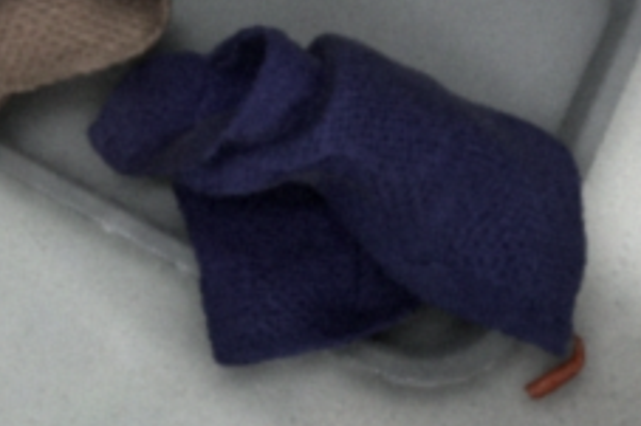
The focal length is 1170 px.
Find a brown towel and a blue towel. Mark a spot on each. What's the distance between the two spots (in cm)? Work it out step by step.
Brown towel: pixel (21, 18), depth ≈ 52.5 cm
Blue towel: pixel (393, 184), depth ≈ 48.8 cm
Gap in the image plane ≈ 17.8 cm
Depth gap = 52.5 − 48.8 = 3.7 cm
Total distance = √(gap in the image plane² + depth gap²) = √(17.8² + 3.7²) = 18.2 cm
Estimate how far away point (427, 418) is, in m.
0.51
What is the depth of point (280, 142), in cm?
48.7
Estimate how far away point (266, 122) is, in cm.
48.5
